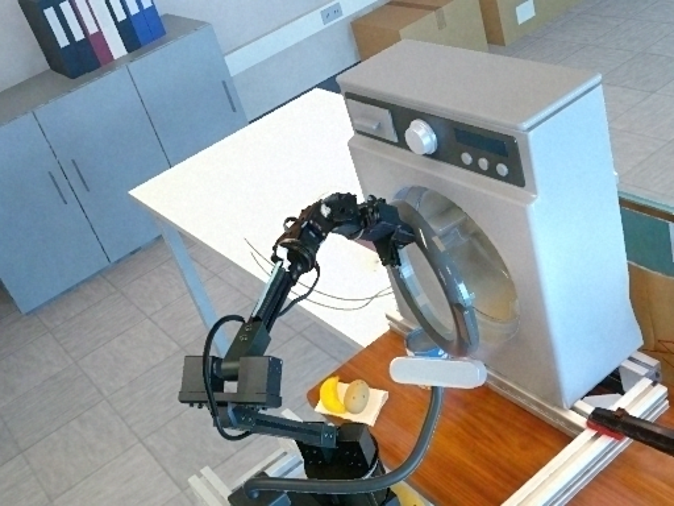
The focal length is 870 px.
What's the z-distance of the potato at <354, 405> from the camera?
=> Looks like 1.38 m.
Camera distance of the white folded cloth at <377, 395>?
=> Close to 1.41 m.
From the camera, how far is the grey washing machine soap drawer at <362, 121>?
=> Its depth is about 1.26 m.
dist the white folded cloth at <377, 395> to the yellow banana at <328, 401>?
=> Best guess: 0.08 m.
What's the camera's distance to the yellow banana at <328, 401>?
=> About 1.41 m.
